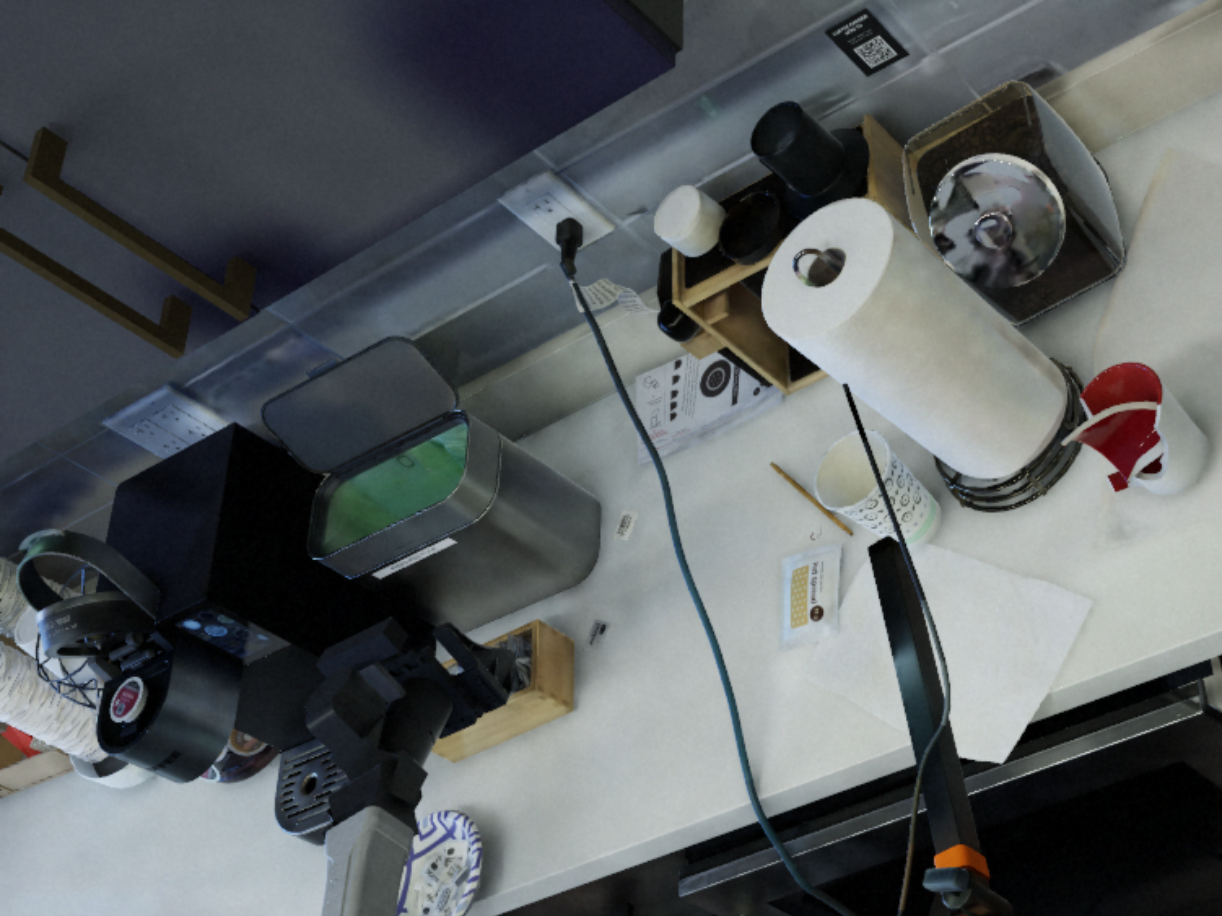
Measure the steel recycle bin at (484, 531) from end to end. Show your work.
True span ≈ 36.1 cm
Opposite edges: (291, 387), (540, 601)
Span in the image = √((540 − 291)² + (601 − 387)²) = 328 px
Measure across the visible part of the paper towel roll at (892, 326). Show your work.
True span ≈ 31.4 cm
Opposite edges: (789, 234), (1036, 456)
Span in the image = √((1036 − 789)² + (456 − 234)²) = 332 px
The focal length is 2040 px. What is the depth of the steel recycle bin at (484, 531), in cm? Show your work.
Distance from the camera = focal length × true span ÷ span in the image = 2040 × 36.1 ÷ 328 = 224.5 cm
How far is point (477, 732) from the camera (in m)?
2.219
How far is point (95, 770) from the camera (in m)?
2.669
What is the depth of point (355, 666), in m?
1.949
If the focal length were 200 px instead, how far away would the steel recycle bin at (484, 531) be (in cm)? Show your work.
Distance from the camera = focal length × true span ÷ span in the image = 200 × 36.1 ÷ 328 = 22.0 cm
